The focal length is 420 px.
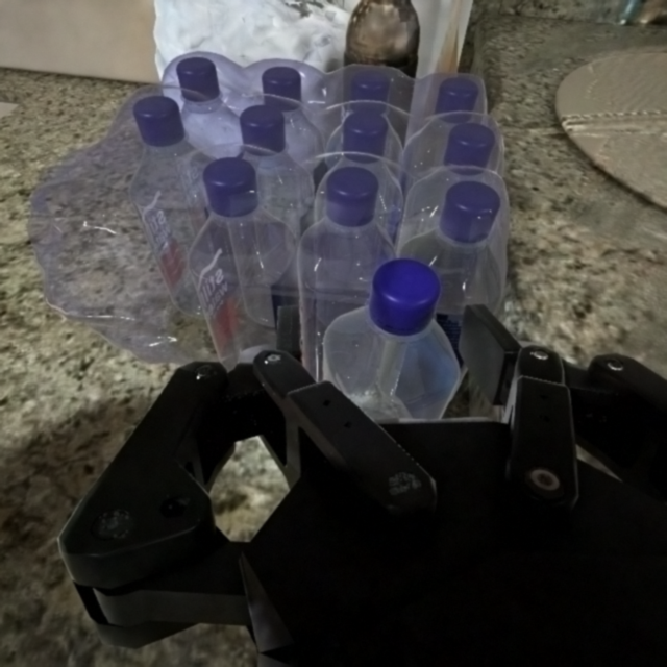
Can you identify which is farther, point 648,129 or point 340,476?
point 648,129

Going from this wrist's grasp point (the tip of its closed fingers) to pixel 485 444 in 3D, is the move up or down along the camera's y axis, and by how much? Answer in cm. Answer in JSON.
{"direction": "down", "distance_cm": 2.9}

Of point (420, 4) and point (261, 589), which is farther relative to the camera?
point (420, 4)

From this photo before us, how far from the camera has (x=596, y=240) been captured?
0.295 metres

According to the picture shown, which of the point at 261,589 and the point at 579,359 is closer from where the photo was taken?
the point at 261,589

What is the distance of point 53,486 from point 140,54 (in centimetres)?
64.7

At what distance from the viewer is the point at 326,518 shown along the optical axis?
76mm

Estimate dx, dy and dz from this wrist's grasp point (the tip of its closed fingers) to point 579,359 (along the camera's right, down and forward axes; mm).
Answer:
(117, 18, 59)

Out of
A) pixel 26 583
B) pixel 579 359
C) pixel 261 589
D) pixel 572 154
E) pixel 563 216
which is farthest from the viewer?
pixel 572 154

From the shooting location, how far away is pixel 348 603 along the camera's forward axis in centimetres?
6.3

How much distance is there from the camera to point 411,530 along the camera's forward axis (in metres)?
0.072

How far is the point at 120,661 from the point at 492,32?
721 mm

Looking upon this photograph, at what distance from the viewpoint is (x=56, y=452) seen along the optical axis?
31.1 cm

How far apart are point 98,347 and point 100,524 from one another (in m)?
0.342

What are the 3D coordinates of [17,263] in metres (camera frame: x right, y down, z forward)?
(-0.321, -0.071, 0.430)

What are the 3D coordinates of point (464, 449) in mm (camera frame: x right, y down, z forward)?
(29, 25, 93)

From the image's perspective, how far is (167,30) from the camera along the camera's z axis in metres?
0.419

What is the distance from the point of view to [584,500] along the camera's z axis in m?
0.081

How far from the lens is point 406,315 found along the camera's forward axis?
172 mm

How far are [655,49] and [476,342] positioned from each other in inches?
24.15

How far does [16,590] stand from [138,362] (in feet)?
0.556

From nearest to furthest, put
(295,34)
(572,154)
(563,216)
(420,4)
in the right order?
(563,216) → (572,154) → (295,34) → (420,4)

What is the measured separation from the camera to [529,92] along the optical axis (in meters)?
0.438

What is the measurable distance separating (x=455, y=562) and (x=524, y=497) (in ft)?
0.055

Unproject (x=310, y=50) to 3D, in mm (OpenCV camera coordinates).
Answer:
(-24, -286, 429)

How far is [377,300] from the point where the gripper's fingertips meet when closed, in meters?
0.009

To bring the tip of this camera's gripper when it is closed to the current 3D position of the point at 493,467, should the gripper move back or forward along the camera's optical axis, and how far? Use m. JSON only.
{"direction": "back", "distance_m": 0.086}
